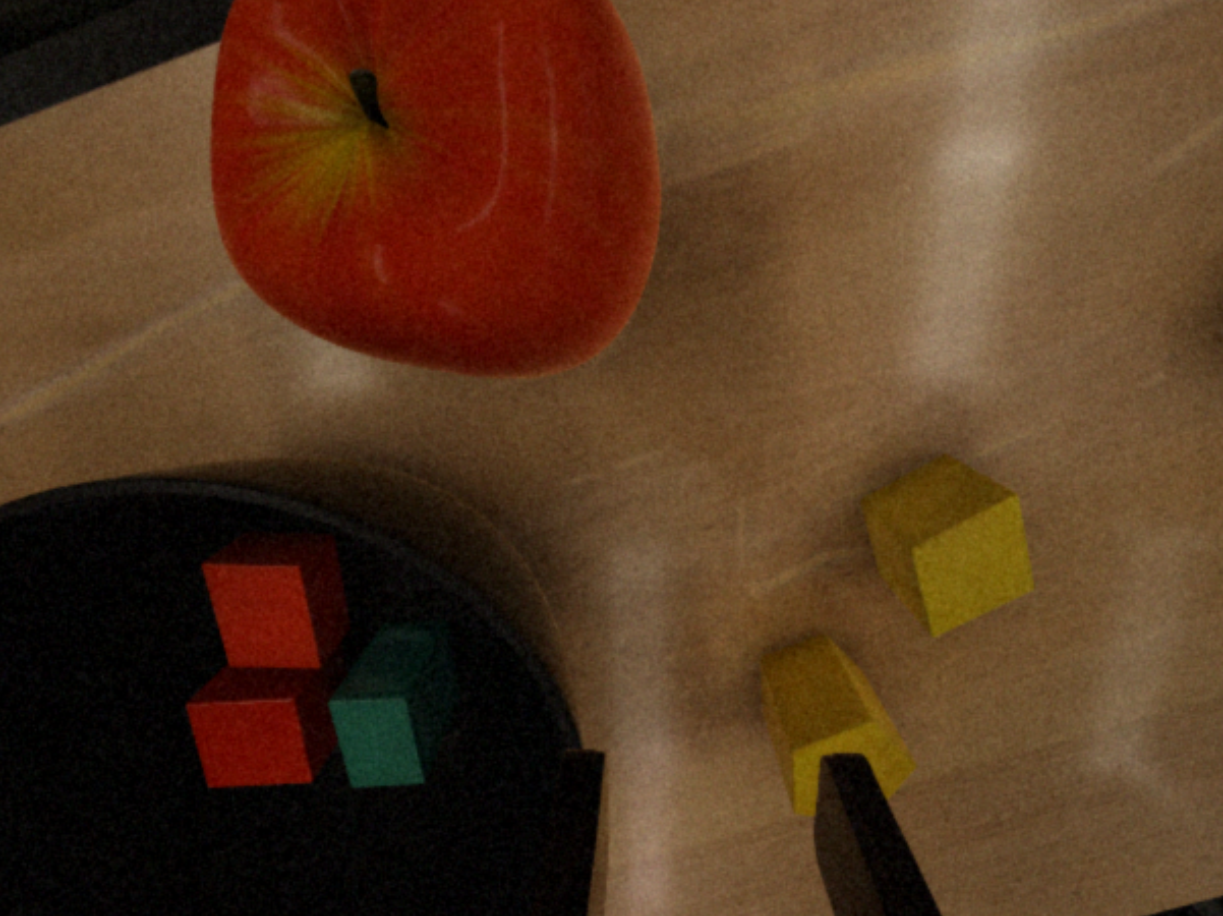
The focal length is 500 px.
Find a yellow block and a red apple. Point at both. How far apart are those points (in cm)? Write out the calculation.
Yellow block: at (953, 524), depth ≈ 14.2 cm
Red apple: at (414, 33), depth ≈ 6.7 cm
Offset across the image ≈ 14.6 cm
Depth offset = 14.2 - 6.7 = 7.5 cm
Distance = sqrt(offset across the image^2 + depth offset^2) = sqrt(14.6^2 + 7.5^2) = 16.4 cm
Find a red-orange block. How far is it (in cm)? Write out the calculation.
Pixel: (267, 577)
Edge pixels: (275, 531), (275, 667)
Span in the image = 667 - 531 = 136 px
Physical span ≈ 4.2 cm
Depth = focal length * physical span / span in the image = 500 * 4.2 / 136 = 15.4 cm
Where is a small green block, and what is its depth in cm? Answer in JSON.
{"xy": [401, 743], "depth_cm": 14.9}
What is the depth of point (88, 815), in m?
0.150
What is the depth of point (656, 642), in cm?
18.8
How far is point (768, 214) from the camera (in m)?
0.151
